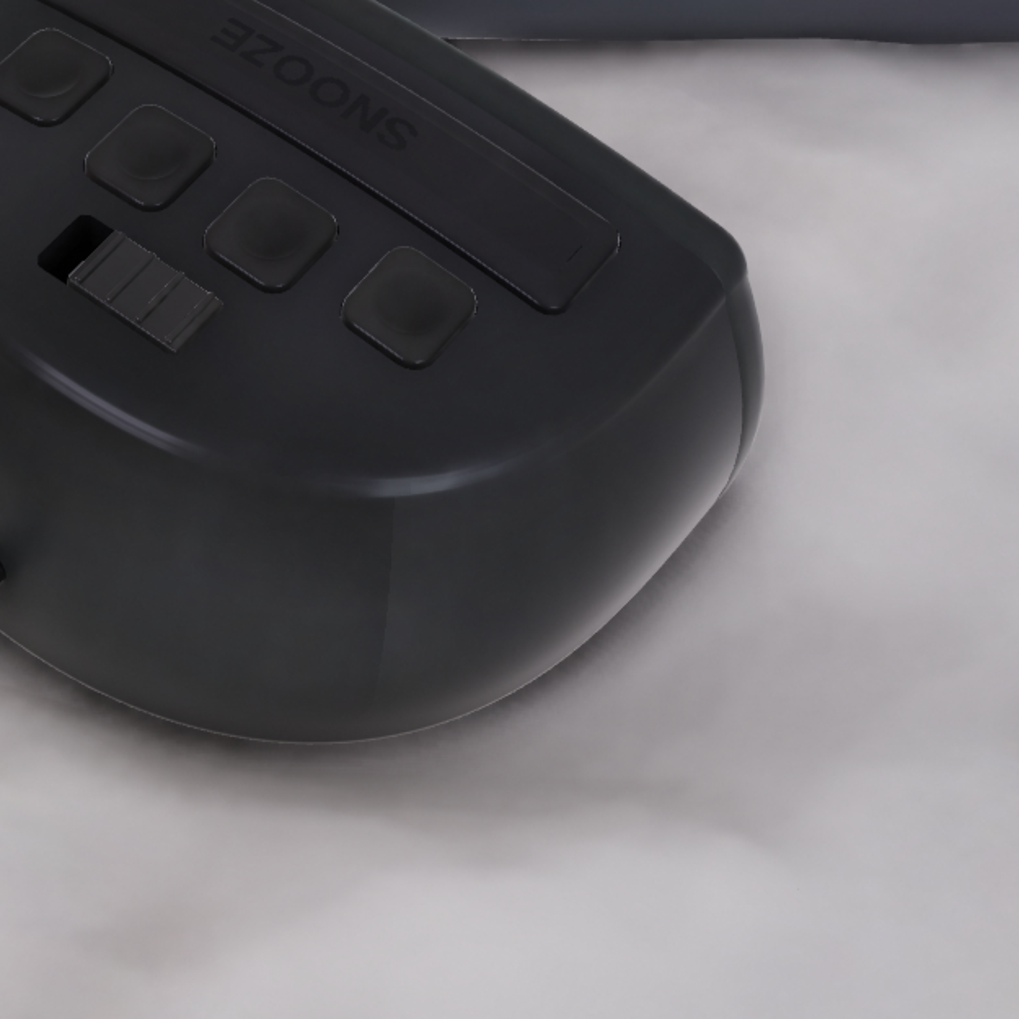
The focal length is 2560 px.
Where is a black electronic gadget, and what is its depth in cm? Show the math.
Pixel: (139, 134)
Edges: (59, 671), (451, 44)
Size in pixels = sqrt((451 - 59)^2 + (671 - 44)^2) = 739 px
True size ≈ 7.5 cm
Distance from the camera = focal length * true size / size in pixels = 2560 * 7.5 / 739 = 26.0 cm
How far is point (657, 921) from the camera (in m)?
0.226
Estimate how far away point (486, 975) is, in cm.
22.3
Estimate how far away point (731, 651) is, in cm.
26.4
